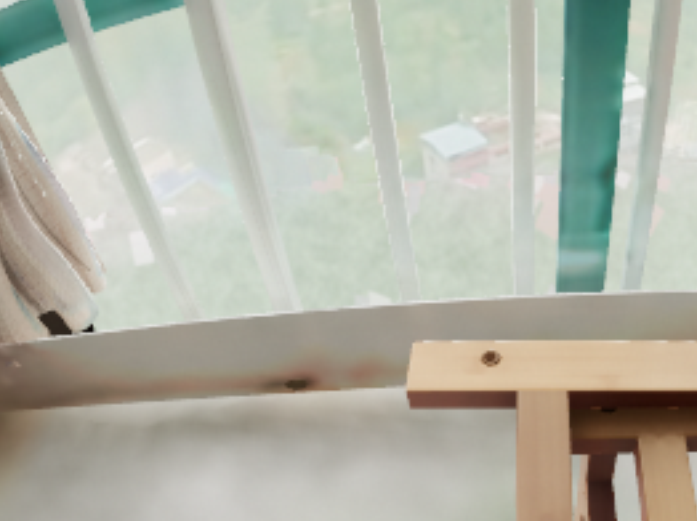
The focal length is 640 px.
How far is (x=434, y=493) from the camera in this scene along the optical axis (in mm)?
549

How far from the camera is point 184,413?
696 millimetres

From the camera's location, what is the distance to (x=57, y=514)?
0.628m

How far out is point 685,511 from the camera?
0.152 meters

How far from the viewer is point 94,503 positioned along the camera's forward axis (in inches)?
24.70

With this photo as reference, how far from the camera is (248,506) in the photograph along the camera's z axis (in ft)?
1.913

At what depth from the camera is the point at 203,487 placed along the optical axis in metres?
0.612

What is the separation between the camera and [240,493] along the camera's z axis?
59.7 centimetres

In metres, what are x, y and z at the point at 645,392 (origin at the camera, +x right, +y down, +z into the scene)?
(0.089, 0.038, 0.175)

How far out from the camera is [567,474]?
0.521 feet
